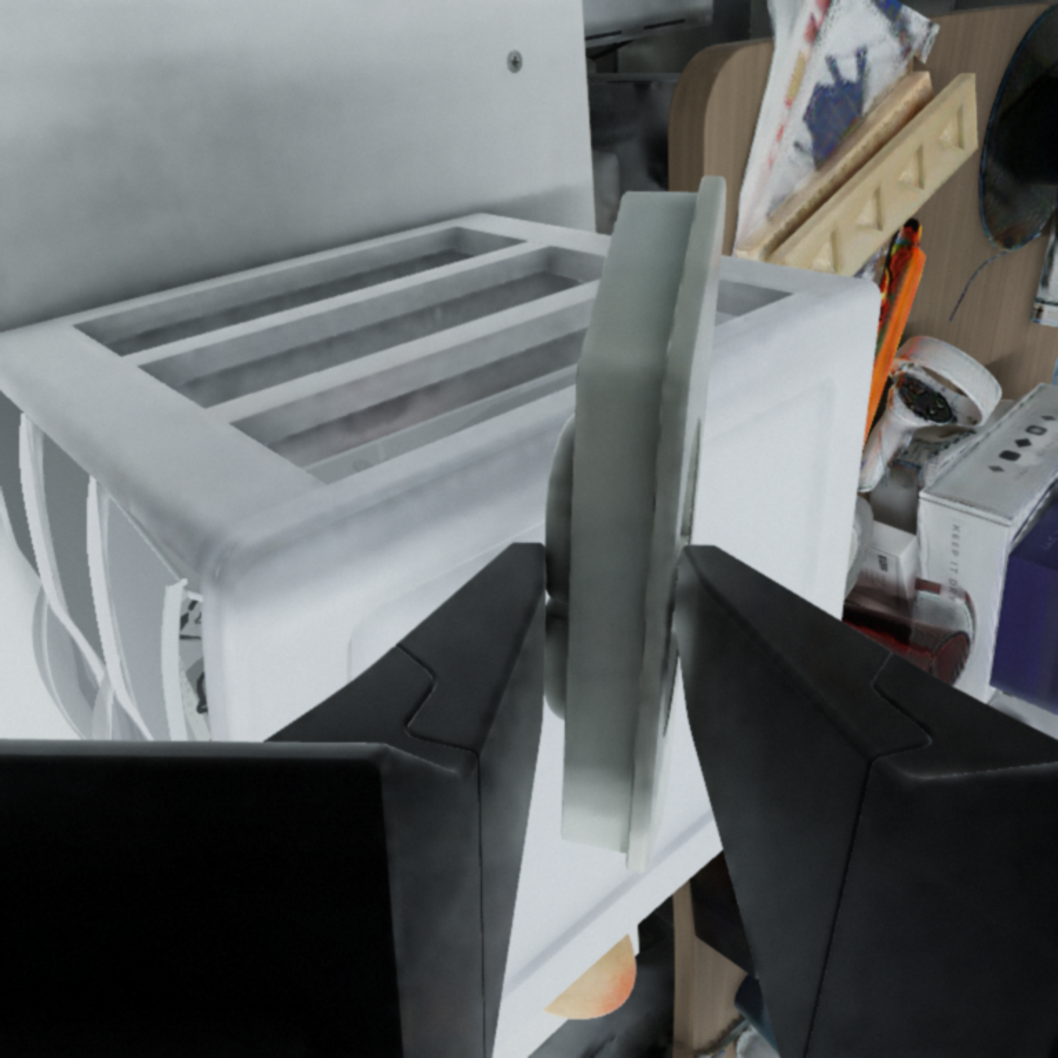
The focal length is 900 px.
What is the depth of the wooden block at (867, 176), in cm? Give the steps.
Actual size ≈ 6.9 cm
Opposite edges: (837, 146), (909, 217)
Size in pixels = √((909 − 837)² + (217 − 146)²) = 101 px
Distance = focal length × actual size / size in pixels = 900 × 6.9 / 101 = 61.5 cm
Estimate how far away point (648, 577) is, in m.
0.095
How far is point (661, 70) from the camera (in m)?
1.319
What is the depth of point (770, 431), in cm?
23.7
